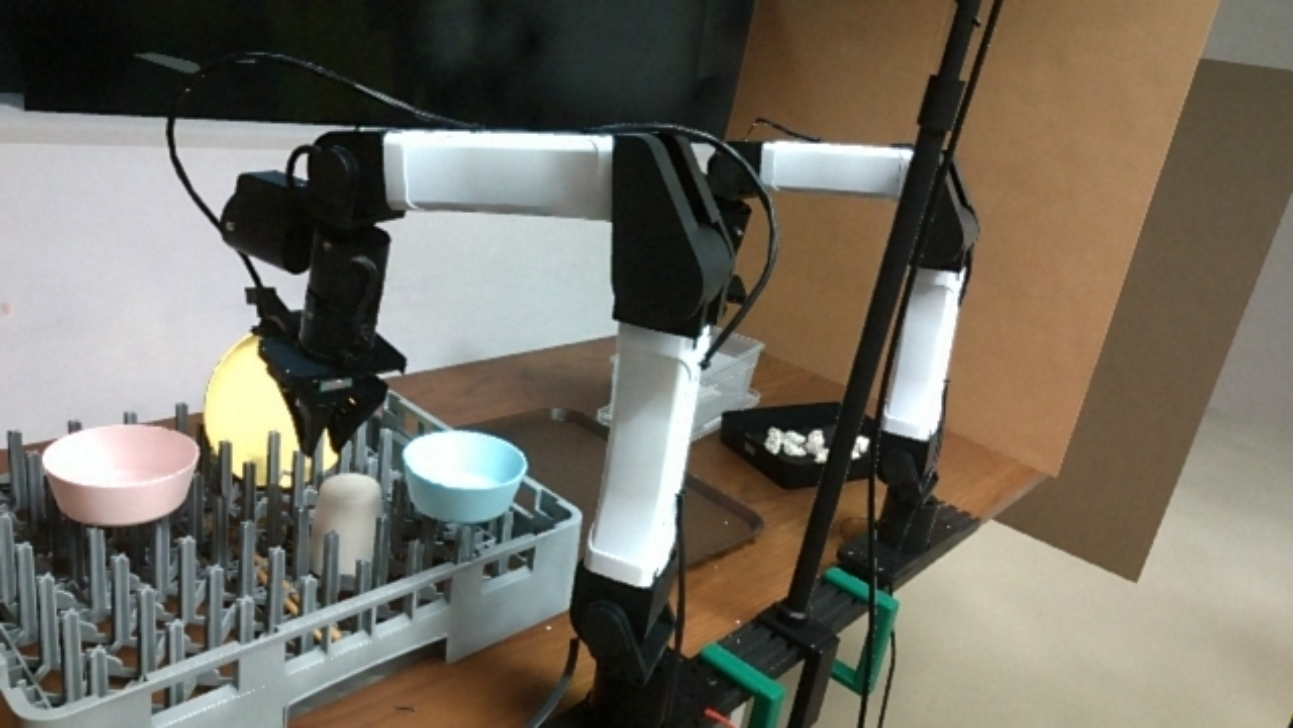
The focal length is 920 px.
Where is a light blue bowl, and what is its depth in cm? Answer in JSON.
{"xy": [473, 476], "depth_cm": 96.1}
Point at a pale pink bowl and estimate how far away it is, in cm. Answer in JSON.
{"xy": [104, 488], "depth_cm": 75.2}
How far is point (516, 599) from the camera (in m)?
0.875
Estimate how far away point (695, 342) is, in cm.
62.6
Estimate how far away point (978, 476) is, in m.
1.450
